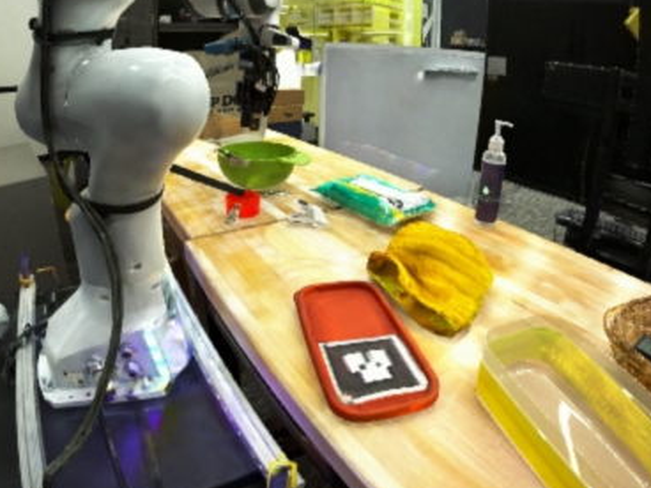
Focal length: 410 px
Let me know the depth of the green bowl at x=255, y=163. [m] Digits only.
0.848
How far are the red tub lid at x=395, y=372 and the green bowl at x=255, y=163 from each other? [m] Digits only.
0.576
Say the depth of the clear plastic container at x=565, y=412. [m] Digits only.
0.346
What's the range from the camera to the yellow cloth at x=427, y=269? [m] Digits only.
0.549
